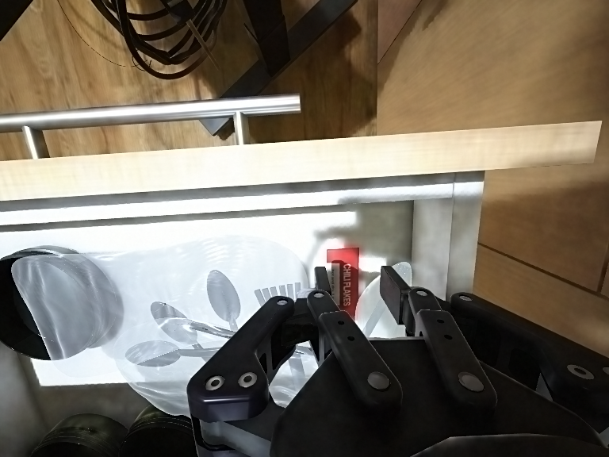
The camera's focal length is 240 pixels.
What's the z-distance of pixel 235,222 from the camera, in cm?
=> 20.1 cm
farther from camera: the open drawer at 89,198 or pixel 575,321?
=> pixel 575,321
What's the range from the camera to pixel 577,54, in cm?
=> 19.9 cm
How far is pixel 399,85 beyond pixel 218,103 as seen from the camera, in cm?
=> 42.8 cm
